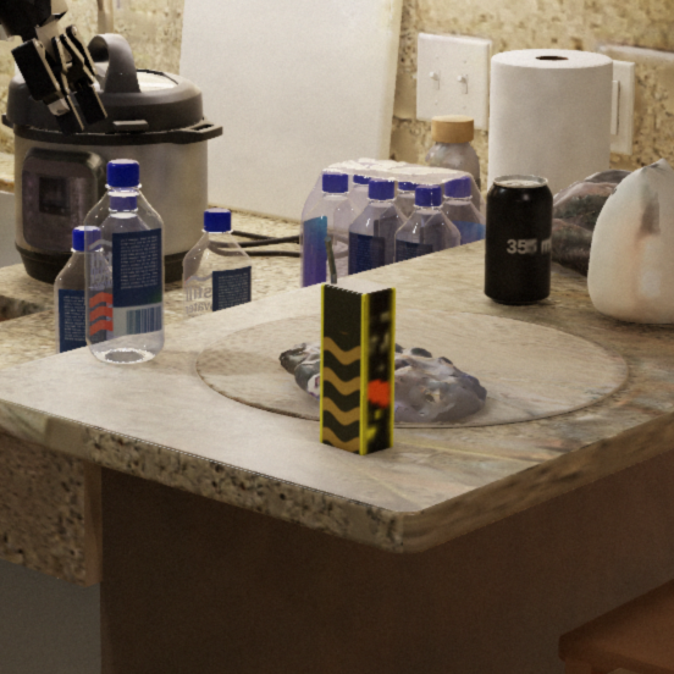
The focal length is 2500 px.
Check which of the black drink can at pixel 515,206 and the surface at 271,434 is farther from the camera.
the black drink can at pixel 515,206
If I'm looking through this camera, how far away is the surface at 668,277 in metres?
2.4 m
In this picture, how far from the camera is the surface at 513,104 in metres?
2.9 m
